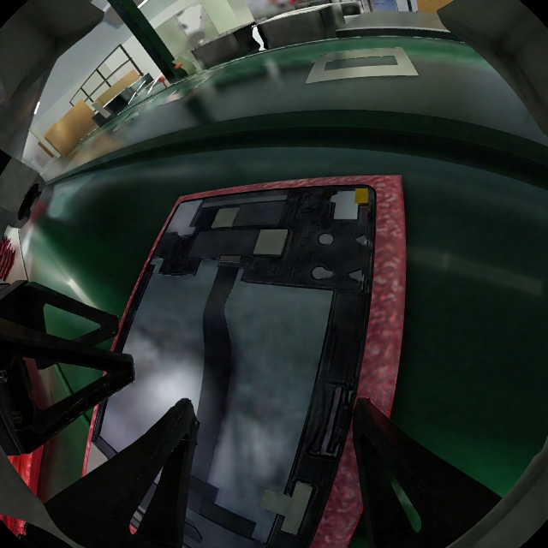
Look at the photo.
In this image, the depth of the point at column 306, row 306 is roughly 0.123 meters.
From the viewpoint of this photo, the point at column 170, row 166 is 0.280 meters away.
For the point at column 173, row 202 versus the point at column 194, row 524, closer to the camera is the point at column 194, row 524.
Taking depth into account, the point at column 194, row 524 and the point at column 173, row 202 are 0.260 meters apart.
